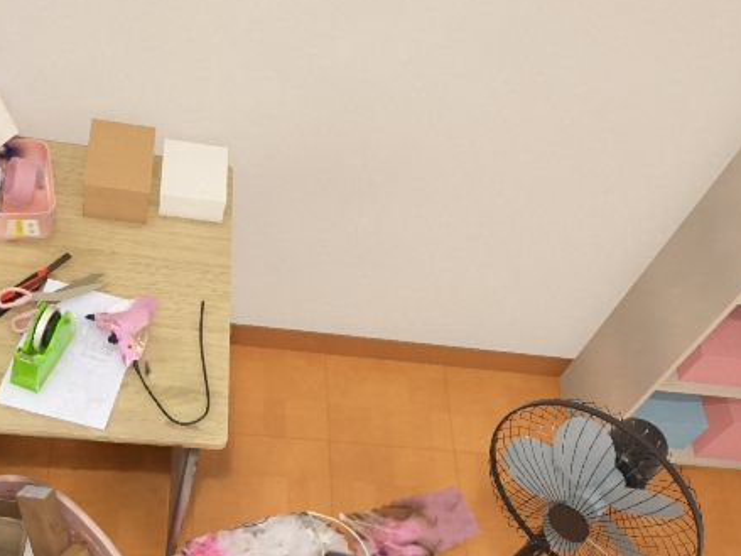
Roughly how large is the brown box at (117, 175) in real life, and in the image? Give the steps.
True span: about 22.5 cm
Opposite edges: (112, 219), (124, 123)
Apparent span = sqrt((124 - 112)^2 + (219 - 123)^2) = 97 px
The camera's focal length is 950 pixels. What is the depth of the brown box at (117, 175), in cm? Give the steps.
Depth = focal length * true span / apparent span = 950 * 22.5 / 97 = 220.4 cm
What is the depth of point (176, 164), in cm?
218.7
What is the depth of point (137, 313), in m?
2.000
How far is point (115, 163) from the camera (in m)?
2.100
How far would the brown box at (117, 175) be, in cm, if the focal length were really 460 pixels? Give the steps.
Depth = focal length * true span / apparent span = 460 * 22.5 / 97 = 106.7 cm
